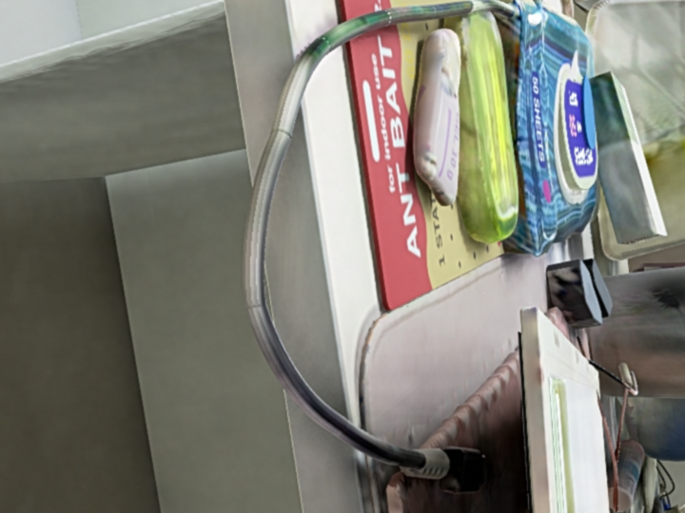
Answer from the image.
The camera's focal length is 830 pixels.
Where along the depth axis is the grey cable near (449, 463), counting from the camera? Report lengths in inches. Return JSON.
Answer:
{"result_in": 8.9}
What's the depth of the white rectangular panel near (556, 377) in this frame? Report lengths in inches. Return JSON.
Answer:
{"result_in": 7.6}
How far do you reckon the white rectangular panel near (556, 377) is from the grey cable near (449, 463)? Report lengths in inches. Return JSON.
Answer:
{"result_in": 1.8}
